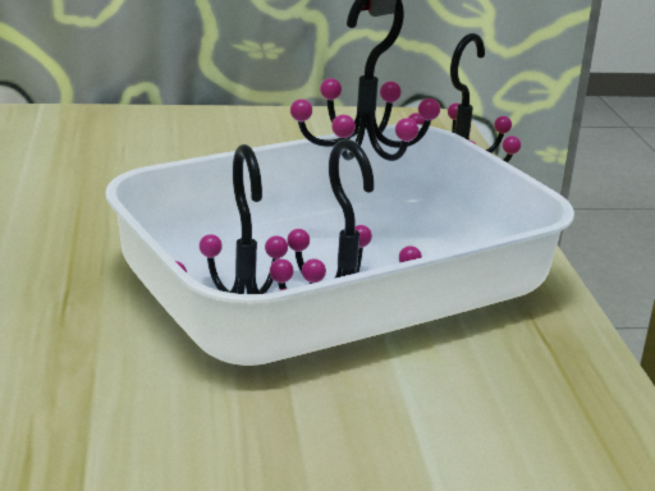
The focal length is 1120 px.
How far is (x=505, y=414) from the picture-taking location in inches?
31.58

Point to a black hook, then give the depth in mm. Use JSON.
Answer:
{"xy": [330, 85], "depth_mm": 1002}

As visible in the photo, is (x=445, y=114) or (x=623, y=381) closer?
(x=623, y=381)

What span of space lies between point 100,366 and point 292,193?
293mm

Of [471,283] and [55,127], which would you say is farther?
[55,127]

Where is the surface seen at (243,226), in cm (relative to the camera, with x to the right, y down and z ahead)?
(-6.5, -1.4, 86.9)

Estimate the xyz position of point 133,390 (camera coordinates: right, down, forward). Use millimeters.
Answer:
(-139, 104, 802)

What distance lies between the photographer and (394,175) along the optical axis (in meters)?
1.101

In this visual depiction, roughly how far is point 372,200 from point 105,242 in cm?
26.1

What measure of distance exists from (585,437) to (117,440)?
322 mm

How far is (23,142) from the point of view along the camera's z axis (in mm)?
1202

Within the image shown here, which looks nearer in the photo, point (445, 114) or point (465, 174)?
point (465, 174)

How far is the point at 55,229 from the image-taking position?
102.2cm

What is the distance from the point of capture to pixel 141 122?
50.23 inches

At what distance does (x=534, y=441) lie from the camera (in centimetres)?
77.5

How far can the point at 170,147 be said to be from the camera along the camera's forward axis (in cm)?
121.3

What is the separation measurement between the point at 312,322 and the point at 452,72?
430 mm

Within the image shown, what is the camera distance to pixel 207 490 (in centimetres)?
70.9
